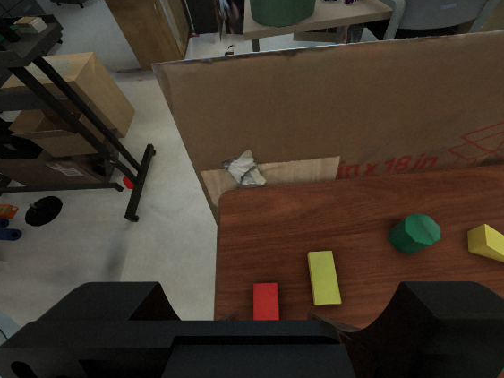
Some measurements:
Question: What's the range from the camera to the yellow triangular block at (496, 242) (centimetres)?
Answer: approx. 24.2 cm

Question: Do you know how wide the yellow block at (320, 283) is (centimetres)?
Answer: approx. 3.1 cm

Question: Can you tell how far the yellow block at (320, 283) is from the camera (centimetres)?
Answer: approx. 23.6 cm

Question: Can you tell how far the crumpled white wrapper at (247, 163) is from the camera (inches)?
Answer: approx. 12.0 in

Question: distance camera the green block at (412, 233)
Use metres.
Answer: approx. 0.233 m

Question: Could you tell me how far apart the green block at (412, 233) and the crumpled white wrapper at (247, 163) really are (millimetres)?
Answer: approx. 231 mm

